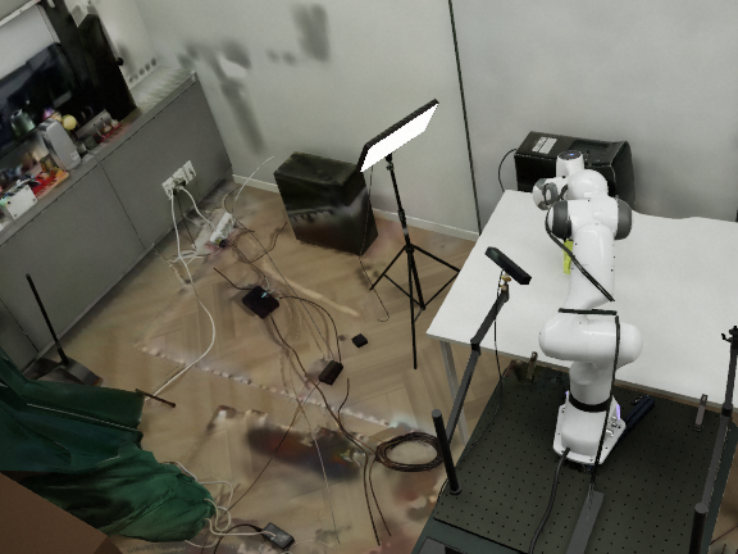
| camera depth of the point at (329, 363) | 3.70 metres. |
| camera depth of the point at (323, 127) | 4.18 metres. |
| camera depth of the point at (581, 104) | 3.24 metres. |
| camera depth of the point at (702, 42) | 2.80 metres. |
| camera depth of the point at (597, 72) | 3.10 metres. |
